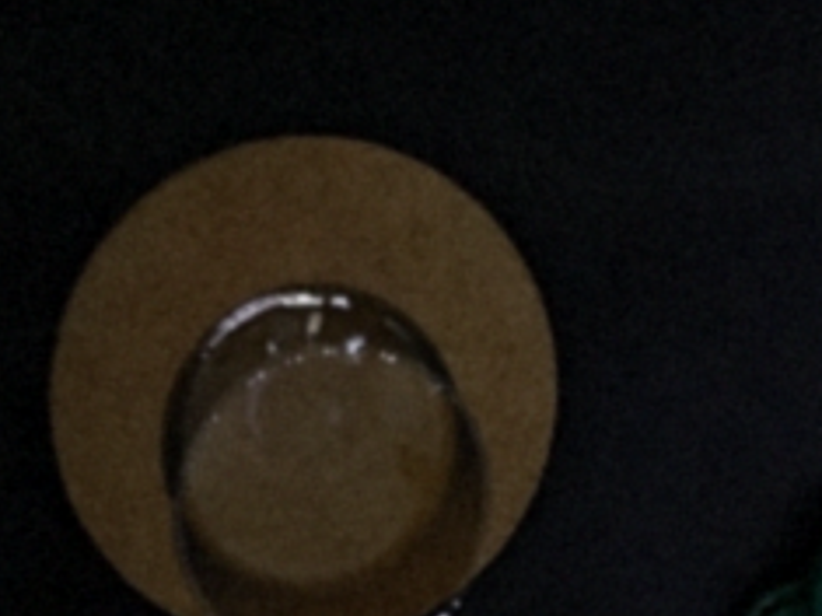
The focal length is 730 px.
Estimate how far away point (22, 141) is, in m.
0.261
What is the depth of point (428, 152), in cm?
28.2
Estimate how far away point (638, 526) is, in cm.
29.1
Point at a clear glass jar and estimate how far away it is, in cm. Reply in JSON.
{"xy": [313, 491], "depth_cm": 25.3}
